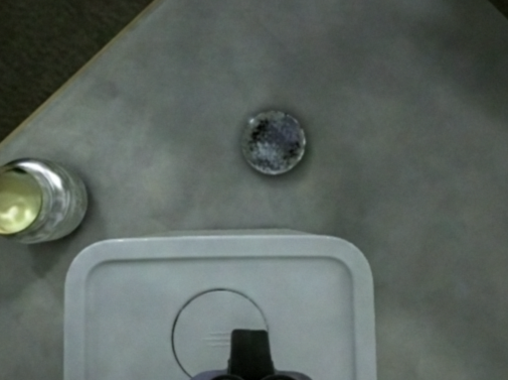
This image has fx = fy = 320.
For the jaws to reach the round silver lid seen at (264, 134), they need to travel 2.0 cm to the right, 12.5 cm up and 19.1 cm forward.
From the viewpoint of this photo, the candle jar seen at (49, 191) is 27.7 cm away.
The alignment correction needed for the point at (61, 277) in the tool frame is 18.8 cm to the left and 2.0 cm down.
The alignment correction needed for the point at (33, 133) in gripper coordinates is 22.1 cm to the left and 12.8 cm up.
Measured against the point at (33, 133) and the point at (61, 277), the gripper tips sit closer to the point at (61, 277).
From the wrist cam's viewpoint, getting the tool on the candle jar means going up.
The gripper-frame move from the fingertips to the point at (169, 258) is 4.1 cm to the left, 2.9 cm up and 4.1 cm forward.
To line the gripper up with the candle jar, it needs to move 17.0 cm to the left.
